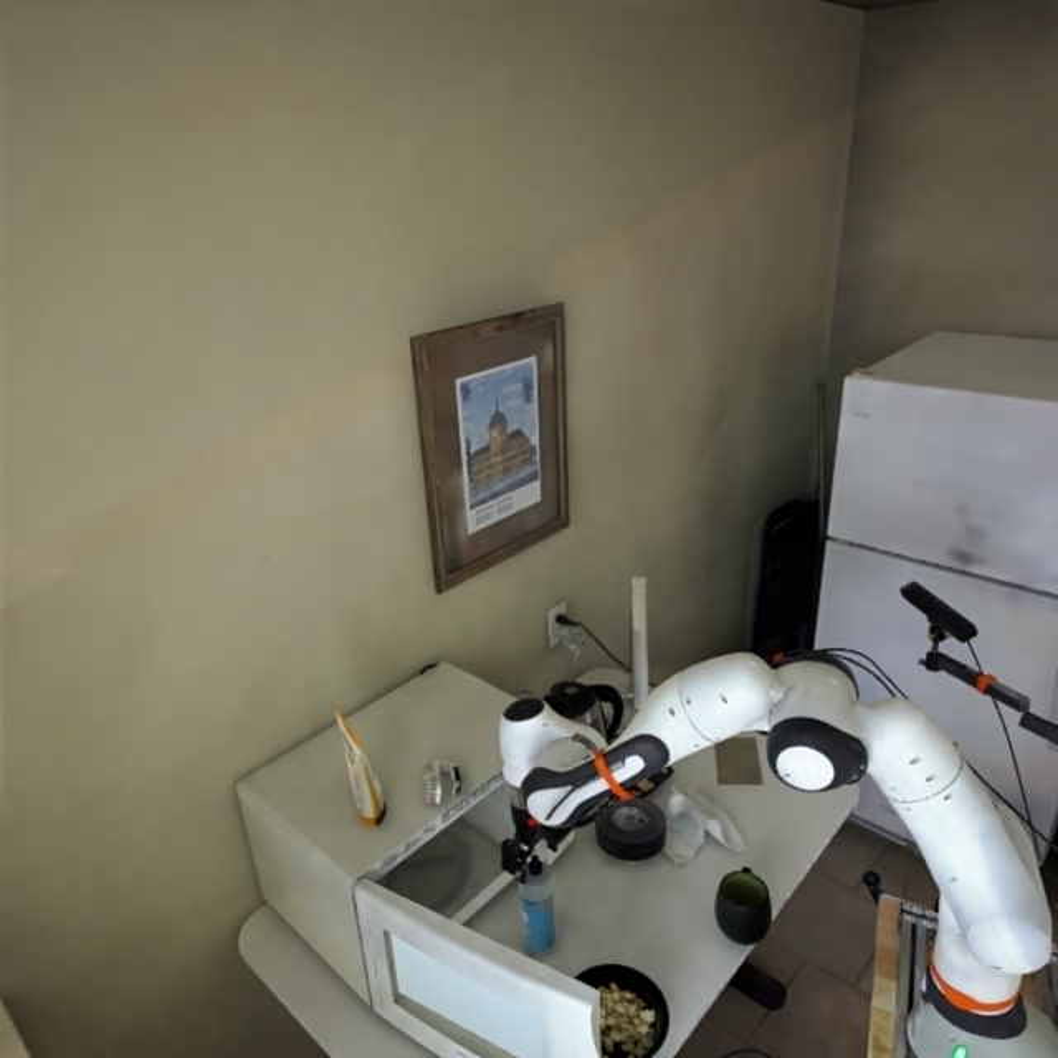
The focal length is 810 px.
Q: hey which is further back, the flat brown rectangle @ (743, 754) or the dark tape roll
A: the flat brown rectangle
Q: How far is the black bowl @ (652, 999) away from the white napkin @ (701, 814)?
A: about 0.42 m
Q: Determine the physical width of the dark green mug.
A: about 0.10 m
